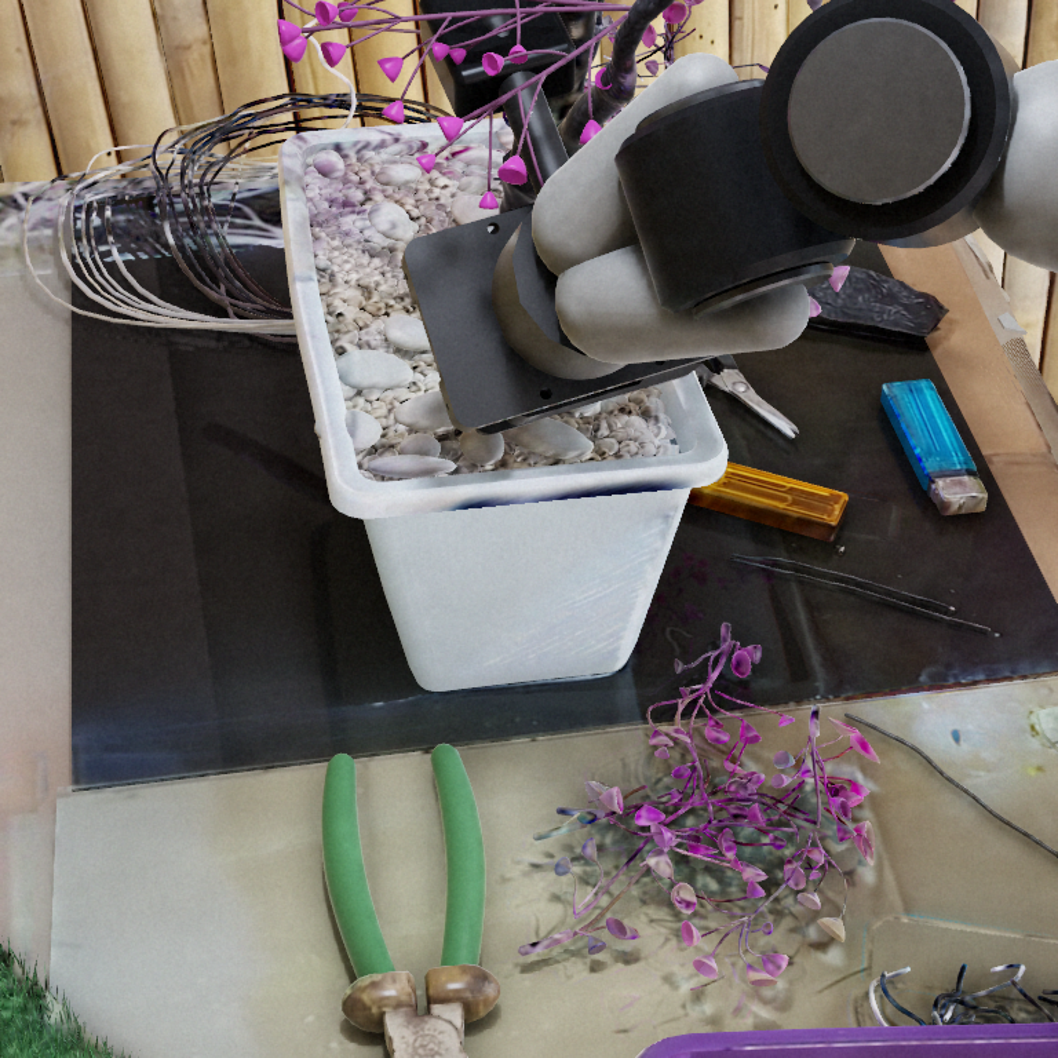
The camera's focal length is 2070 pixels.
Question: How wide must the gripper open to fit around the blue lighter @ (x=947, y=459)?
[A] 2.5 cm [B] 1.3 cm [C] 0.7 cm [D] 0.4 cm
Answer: A

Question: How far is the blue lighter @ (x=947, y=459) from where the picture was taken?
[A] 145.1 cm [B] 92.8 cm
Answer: B

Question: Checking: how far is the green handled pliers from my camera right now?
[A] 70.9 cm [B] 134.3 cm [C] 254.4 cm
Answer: A

